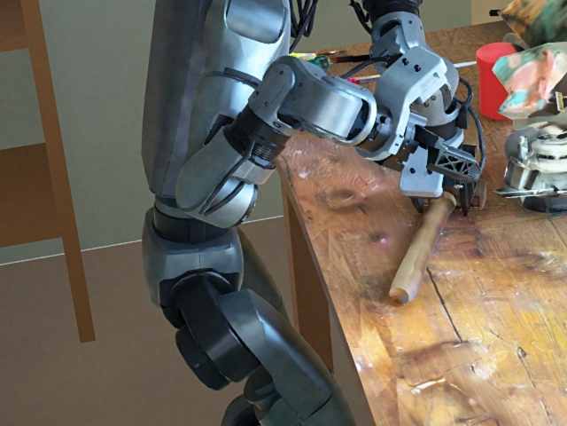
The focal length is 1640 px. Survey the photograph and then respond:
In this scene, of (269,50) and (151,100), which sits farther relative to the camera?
(151,100)

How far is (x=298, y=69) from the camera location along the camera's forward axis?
158.6 centimetres

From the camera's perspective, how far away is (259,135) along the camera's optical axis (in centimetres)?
160.3

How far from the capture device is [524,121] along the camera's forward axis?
2.108 meters

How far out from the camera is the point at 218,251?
1945mm

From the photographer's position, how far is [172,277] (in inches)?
76.61

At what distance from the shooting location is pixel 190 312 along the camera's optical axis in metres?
1.924

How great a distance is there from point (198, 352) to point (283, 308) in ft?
0.983

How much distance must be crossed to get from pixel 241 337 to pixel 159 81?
1.017 ft

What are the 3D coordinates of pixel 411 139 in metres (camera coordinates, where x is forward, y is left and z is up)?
(1.619, -0.126, 0.072)

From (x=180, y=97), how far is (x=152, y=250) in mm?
234

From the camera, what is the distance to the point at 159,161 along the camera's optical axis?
6.087 feet

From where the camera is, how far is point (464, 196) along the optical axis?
1.935 meters

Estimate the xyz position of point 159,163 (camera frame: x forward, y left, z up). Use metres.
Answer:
(1.857, 0.140, 0.056)

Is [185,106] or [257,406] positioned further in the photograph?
[257,406]

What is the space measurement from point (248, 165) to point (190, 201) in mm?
75

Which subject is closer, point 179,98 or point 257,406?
point 179,98
